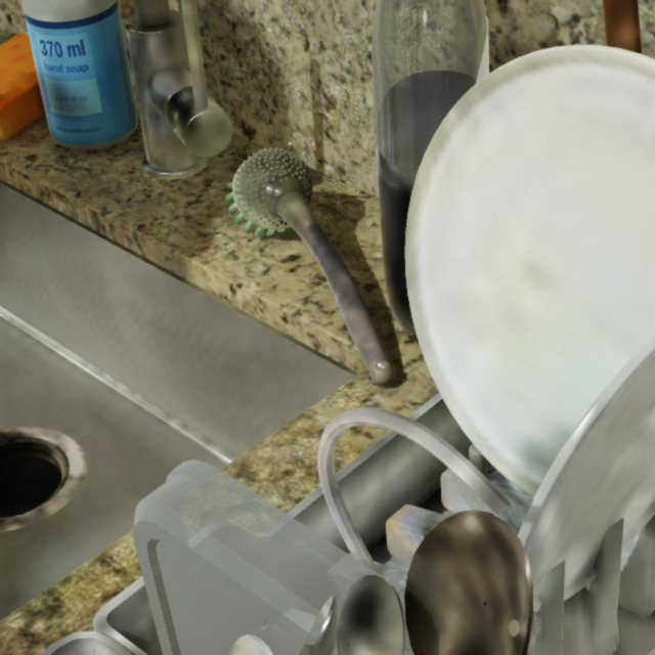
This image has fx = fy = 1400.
1. Range to pixel column 278, row 481? A rough figure will do.
70 cm
2. How far away does the spoon at column 369, row 626 sit from the point where this was shot? A rough figure will do.
35 cm
3. Tell me which of the translucent container at column 279, row 564 and the utensil at column 443, row 611 is more distant from the lens.
the translucent container
4. Camera-to-dish brush at column 271, row 192 range? A rough figure will do.
84 cm
5. What is the direct line distance between the spoon at column 369, row 626 and the dish brush at column 271, row 192? A rough figure will do.
51 cm
